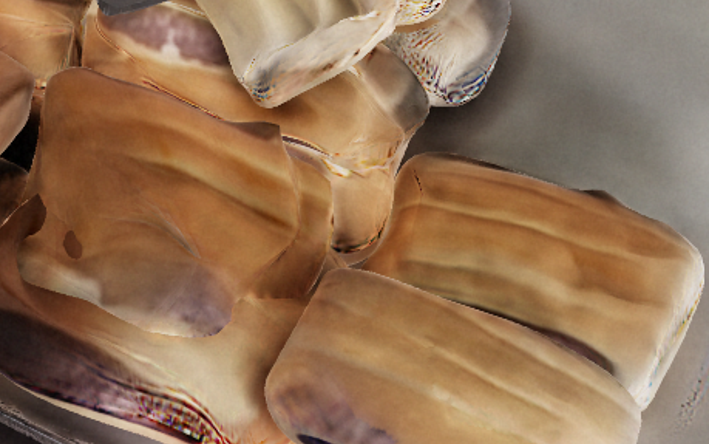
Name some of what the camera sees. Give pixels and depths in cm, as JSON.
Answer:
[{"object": "golden filled bun", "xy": [121, 186], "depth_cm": 49.4}]

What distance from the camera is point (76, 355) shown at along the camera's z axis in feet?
1.57

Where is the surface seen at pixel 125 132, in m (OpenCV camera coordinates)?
(-0.075, -0.029, 0.504)

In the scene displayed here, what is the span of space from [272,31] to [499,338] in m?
0.13

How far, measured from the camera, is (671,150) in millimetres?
611

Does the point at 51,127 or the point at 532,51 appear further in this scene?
the point at 532,51

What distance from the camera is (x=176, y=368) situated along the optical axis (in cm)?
47.1

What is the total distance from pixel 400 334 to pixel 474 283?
0.221ft

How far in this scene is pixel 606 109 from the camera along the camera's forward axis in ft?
2.04

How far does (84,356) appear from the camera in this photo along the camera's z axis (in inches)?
18.86

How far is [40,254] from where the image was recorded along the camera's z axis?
1.639ft

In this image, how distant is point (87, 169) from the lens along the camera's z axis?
0.50 metres

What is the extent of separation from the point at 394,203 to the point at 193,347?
11.7 centimetres

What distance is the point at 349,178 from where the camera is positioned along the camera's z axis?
0.54 meters

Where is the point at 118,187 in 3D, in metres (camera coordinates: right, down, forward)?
(-0.076, -0.011, 0.494)

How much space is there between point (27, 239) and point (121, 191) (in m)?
0.04
